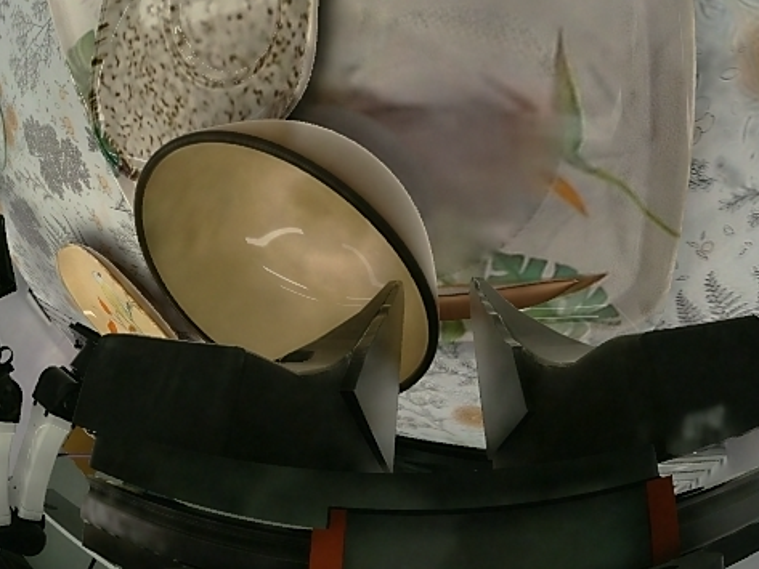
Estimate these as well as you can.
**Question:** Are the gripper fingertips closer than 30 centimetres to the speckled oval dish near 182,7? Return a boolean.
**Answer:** true

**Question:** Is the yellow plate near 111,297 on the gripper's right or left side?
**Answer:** left

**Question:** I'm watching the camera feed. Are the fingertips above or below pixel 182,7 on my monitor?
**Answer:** below

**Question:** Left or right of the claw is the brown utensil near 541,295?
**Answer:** right

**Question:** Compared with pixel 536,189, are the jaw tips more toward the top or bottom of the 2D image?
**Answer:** bottom

